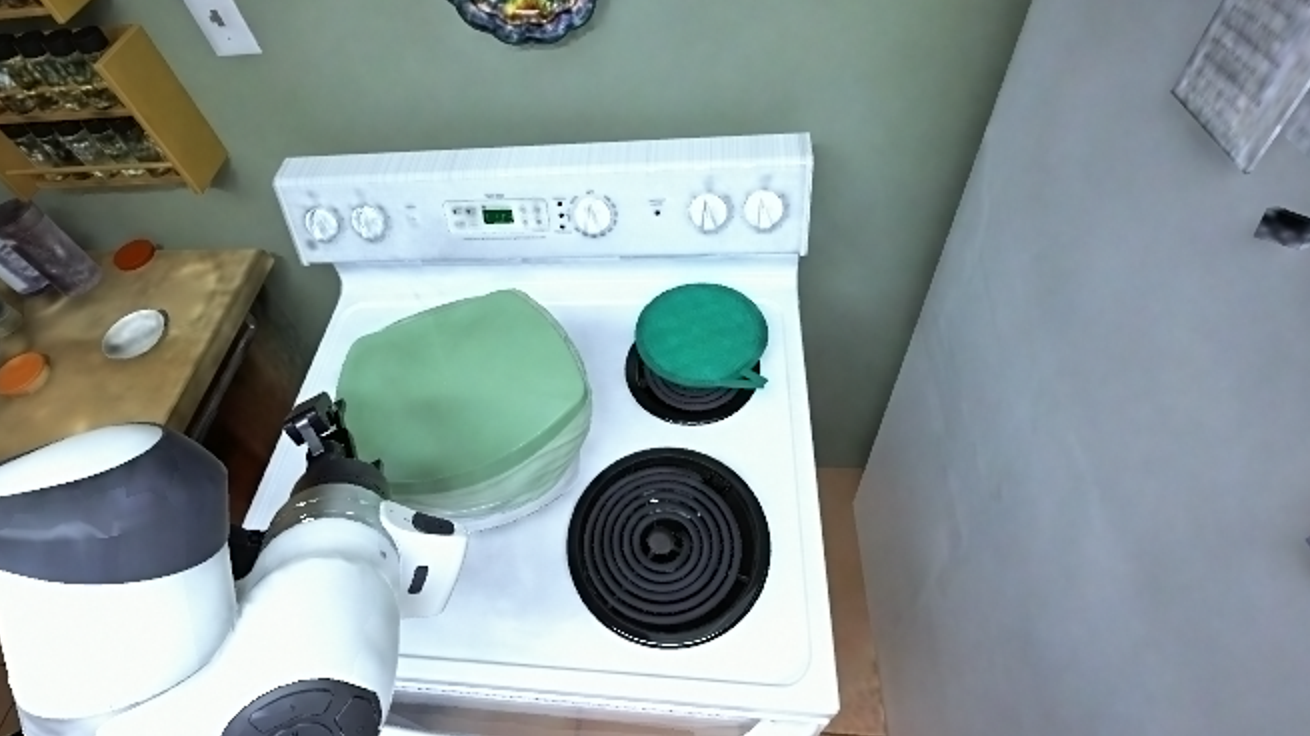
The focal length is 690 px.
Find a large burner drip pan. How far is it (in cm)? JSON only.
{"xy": [755, 541], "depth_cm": 83.4}
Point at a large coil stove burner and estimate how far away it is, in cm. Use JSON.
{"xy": [663, 593], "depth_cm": 79.5}
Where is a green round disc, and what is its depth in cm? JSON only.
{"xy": [701, 315], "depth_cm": 102.6}
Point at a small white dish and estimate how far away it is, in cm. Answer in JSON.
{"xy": [127, 345], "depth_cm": 117.2}
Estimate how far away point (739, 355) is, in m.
0.97
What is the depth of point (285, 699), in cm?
30.2
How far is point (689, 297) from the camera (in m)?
1.05
